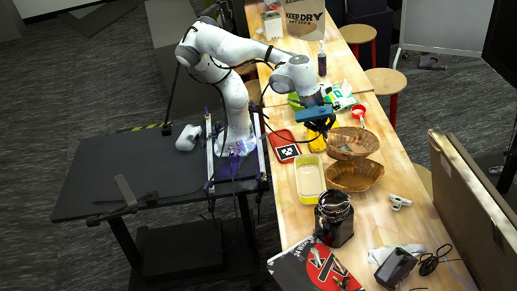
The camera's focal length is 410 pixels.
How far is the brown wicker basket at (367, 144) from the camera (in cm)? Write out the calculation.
Real size ≈ 22.6 cm
Edges: (325, 143), (380, 143)
Apparent size = 380 − 325 = 55 px
Distance from the camera = focal length × real size ÷ apparent size = 410 × 22.6 ÷ 55 = 168.5 cm
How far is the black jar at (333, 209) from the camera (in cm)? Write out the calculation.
Real size ≈ 21.5 cm
Edges: (333, 188), (333, 248)
Apparent size = 248 − 188 = 60 px
Distance from the camera = focal length × real size ÷ apparent size = 410 × 21.5 ÷ 60 = 146.9 cm
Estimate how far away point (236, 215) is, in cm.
185.3
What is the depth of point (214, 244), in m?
2.510
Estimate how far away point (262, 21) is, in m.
2.772
